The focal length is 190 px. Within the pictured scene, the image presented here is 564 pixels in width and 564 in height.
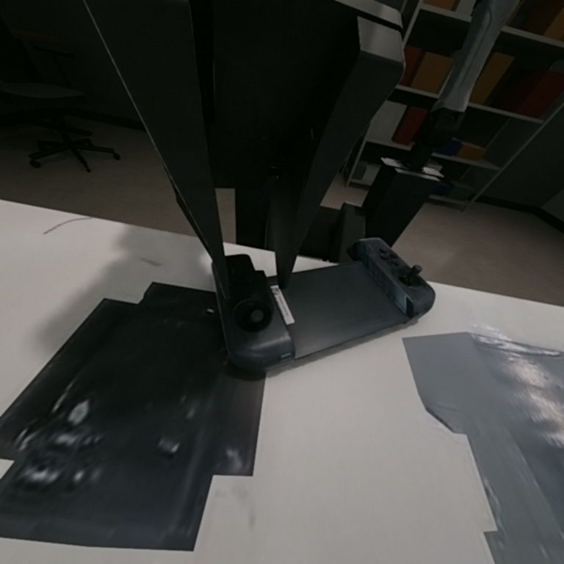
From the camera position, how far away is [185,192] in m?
0.081

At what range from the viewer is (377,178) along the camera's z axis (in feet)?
2.320

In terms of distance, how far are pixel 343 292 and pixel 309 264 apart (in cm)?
6.0

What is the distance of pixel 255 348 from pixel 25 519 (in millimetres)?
129

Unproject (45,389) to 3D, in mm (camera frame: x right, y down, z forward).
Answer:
(-151, 68, 122)

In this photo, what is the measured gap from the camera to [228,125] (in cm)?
8.9

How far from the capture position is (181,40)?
0.047 m

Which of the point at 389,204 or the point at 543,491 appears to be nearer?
the point at 543,491

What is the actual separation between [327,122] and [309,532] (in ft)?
0.645

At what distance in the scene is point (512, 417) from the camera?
0.517 ft

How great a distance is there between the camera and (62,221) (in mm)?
222

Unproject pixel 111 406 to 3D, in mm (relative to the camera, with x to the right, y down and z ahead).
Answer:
(-108, 79, 122)

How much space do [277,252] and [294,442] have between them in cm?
12.8

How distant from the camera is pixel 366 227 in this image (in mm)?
734

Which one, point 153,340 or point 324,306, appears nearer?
point 153,340

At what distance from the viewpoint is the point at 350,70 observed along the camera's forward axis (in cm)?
6.1

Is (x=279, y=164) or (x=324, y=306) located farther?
(x=324, y=306)
